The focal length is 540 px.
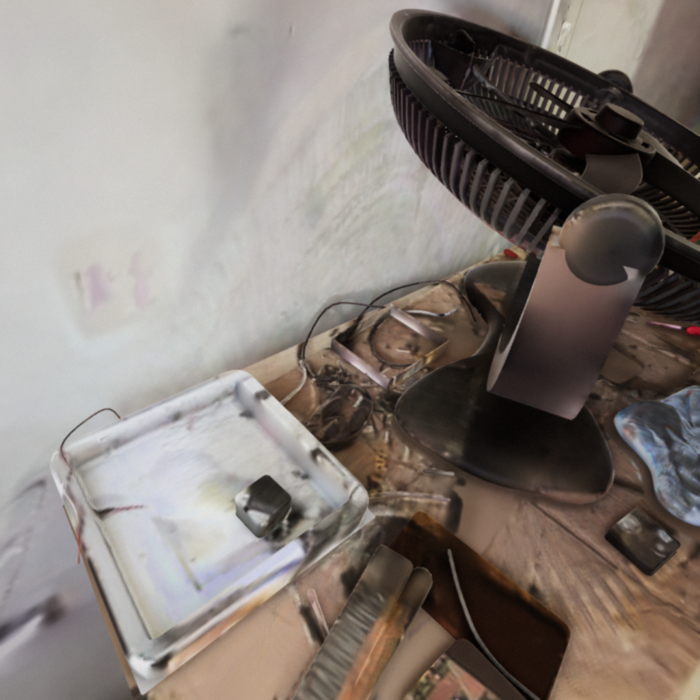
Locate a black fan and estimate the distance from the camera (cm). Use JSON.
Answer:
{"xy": [555, 325], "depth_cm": 36.4}

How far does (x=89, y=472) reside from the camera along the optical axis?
19.78 inches

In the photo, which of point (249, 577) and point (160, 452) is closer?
point (249, 577)

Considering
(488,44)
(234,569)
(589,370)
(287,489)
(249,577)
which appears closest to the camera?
(589,370)

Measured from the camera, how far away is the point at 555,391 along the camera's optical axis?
415 millimetres

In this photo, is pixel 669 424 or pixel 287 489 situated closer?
pixel 287 489

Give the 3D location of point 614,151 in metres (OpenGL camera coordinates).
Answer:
(0.234, 0.176, -0.482)

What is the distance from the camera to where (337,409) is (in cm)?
57.0

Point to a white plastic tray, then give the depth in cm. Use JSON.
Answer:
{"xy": [145, 526], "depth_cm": 46.6}

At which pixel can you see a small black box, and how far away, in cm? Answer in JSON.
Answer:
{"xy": [653, 550], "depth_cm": 48.1}

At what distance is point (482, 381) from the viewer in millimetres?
599

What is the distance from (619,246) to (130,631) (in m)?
0.406

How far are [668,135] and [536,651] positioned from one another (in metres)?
0.605

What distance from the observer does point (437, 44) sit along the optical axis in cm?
58.0

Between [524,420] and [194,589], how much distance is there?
0.350 m

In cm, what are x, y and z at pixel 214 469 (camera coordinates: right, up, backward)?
(-12.8, -11.4, -51.6)

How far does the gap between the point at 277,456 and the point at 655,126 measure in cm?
60.3

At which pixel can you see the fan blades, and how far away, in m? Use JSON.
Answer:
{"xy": [593, 153], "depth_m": 0.489}

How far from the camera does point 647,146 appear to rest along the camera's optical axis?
51.1 cm

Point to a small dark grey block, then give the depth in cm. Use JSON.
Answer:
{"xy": [257, 508], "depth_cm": 46.2}

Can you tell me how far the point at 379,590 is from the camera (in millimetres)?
413

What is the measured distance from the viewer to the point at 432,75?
0.384m

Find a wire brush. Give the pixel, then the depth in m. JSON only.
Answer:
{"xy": [383, 620], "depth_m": 0.397}
